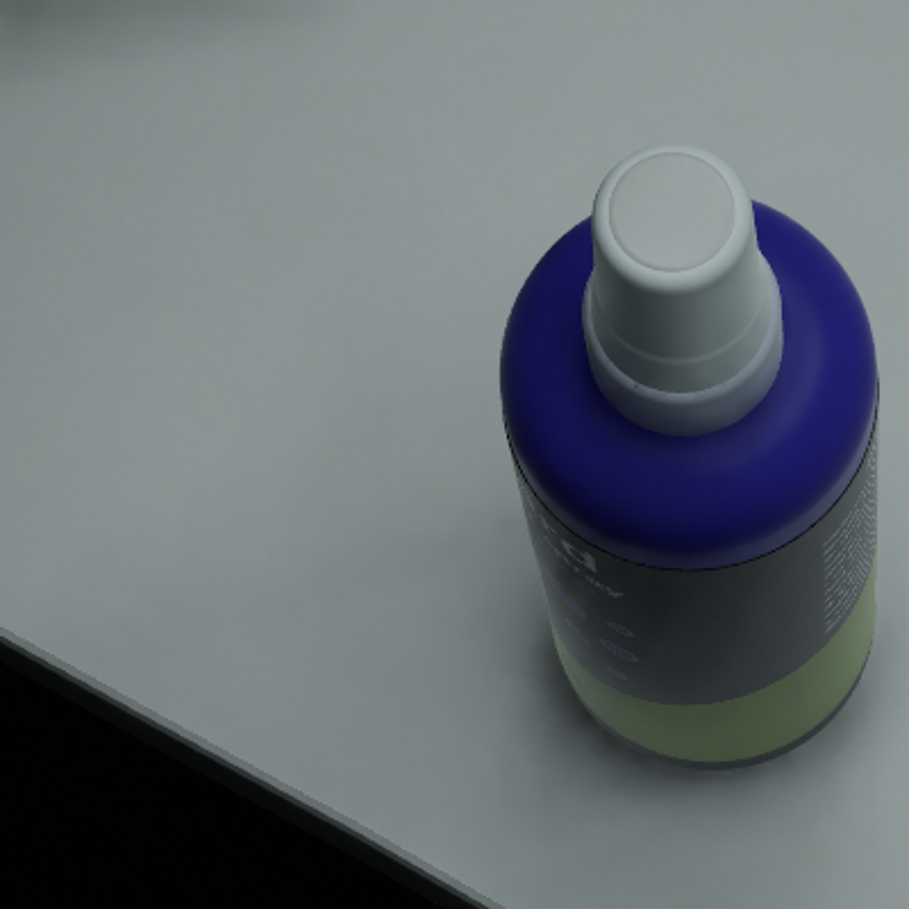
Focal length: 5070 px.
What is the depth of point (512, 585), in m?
0.79
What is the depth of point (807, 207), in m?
0.80
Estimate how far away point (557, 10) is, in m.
0.81
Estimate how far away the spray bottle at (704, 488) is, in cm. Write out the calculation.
Real size ≈ 4.7 cm
Endpoints: (523, 506), (877, 471)
Size in pixels = √((877 − 523)² + (506 − 471)²) = 356 px
Depth = focal length × real size / size in pixels = 5070 × 4.7 / 356 = 66.9 cm
